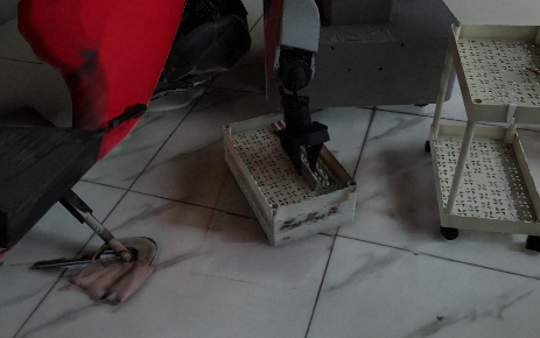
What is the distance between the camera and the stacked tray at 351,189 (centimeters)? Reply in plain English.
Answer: 109.0 cm from the camera.
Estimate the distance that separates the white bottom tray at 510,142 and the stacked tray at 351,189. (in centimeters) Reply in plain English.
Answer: About 46.7 cm.
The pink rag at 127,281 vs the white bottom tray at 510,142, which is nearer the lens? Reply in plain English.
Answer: Looks like the pink rag.
